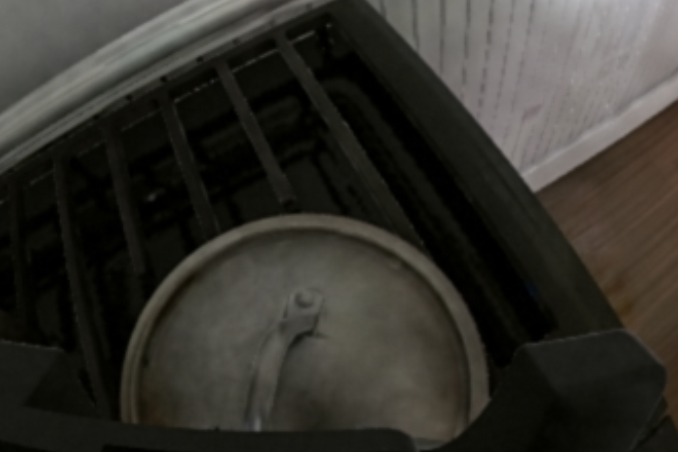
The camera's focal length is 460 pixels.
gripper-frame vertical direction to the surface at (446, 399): down
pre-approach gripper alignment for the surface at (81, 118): 22 cm to the left; 5 cm up
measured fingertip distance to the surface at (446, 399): 9 cm
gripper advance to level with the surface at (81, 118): 35 cm
